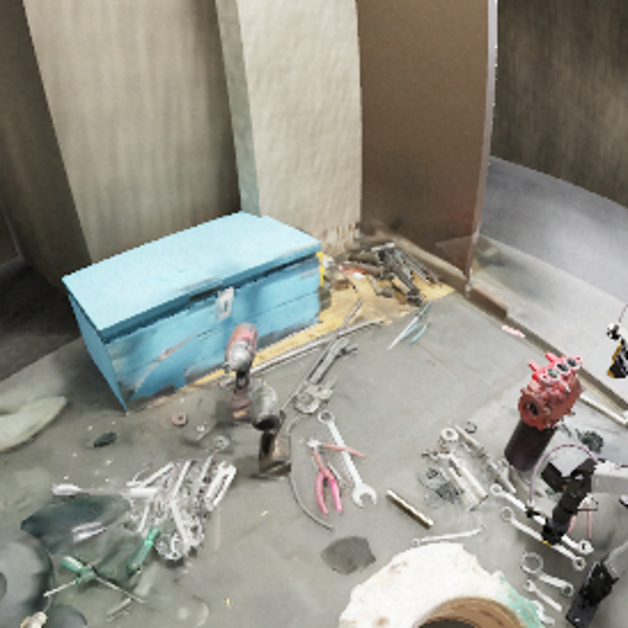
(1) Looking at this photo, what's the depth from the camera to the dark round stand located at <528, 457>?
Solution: By my estimate, the dark round stand located at <528, 457> is 48.0 inches from the camera.
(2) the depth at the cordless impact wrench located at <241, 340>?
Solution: The camera sees the cordless impact wrench located at <241, 340> at a depth of 49.4 inches.
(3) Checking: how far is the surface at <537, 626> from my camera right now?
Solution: The surface at <537, 626> lies at roughly 29.5 inches from the camera.
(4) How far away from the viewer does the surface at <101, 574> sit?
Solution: The depth of the surface at <101, 574> is 35.8 inches.
